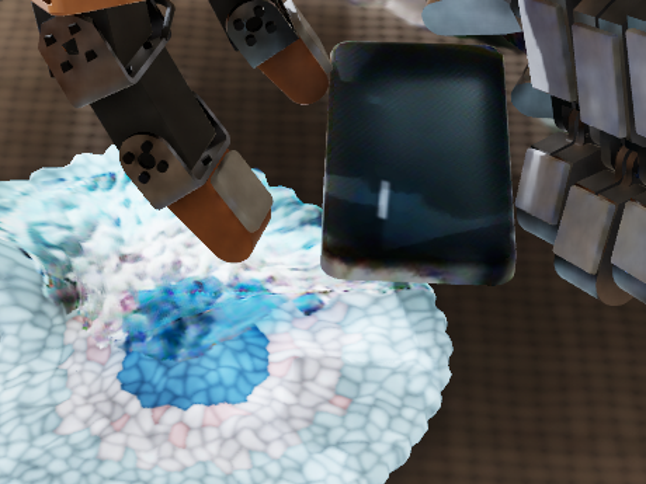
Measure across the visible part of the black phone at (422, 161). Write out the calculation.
Actual size ≈ 6.5 cm
Edges: (325, 158), (511, 165)
Size in the image = √((511 - 325)² + (165 - 158)²) = 186 px
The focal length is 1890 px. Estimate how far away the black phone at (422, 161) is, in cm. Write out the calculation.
Distance from the camera = focal length · actual size / size in the image = 1890 · 6.5 / 186 = 66.0 cm
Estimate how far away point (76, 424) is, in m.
0.67
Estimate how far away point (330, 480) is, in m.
0.65
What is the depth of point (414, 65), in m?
0.70
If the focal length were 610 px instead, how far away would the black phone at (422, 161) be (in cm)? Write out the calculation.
Distance from the camera = focal length · actual size / size in the image = 610 · 6.5 / 186 = 21.3 cm
